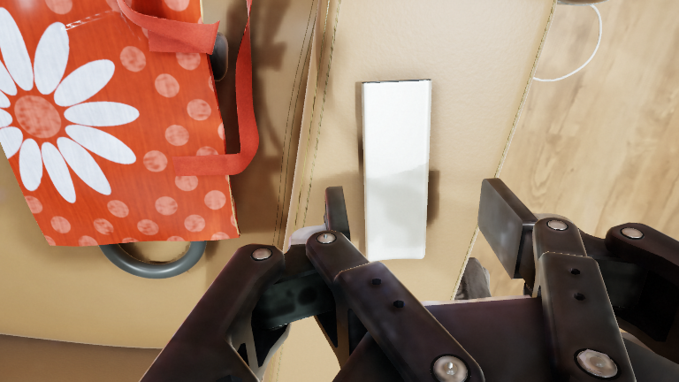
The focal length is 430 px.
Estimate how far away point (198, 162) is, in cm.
39.6
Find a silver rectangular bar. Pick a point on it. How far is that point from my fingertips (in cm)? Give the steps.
Where the fingertips would meet: pixel (408, 201), depth ≈ 17.3 cm
Silver rectangular bar: pixel (400, 183), depth ≈ 20.4 cm
Forward = object depth − fingertip depth = 20.4 − 17.3 = 3.1 cm
Right of the fingertips ≈ 0.1 cm
Down from the fingertips ≈ -0.8 cm
Distance = √(forward² + right² + down²) = √(3.1² + 0.1² + (-0.8)²) = 3.2 cm
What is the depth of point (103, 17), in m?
0.338
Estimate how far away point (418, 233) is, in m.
0.214
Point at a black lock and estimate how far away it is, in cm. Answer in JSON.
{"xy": [140, 265], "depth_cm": 48.4}
